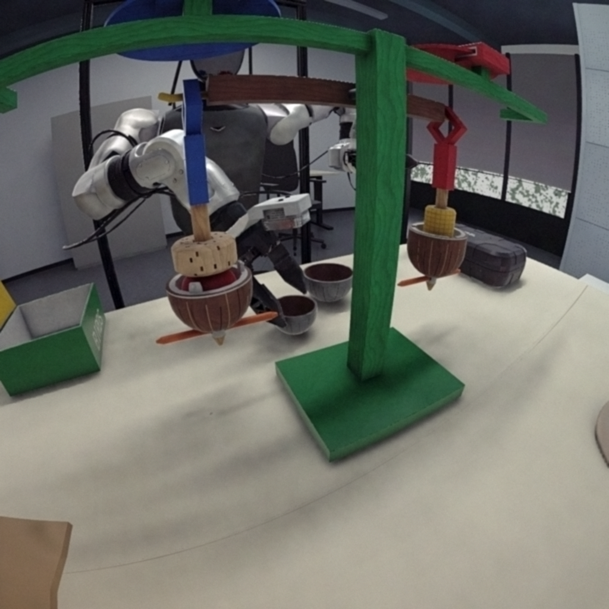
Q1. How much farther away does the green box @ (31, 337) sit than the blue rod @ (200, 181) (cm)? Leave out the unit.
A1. 16.1

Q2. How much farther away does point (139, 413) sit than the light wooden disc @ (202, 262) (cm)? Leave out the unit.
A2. 5.4

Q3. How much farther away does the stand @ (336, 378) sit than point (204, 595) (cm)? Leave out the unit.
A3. 16.2

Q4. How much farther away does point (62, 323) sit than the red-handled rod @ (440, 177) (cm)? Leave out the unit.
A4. 9.2

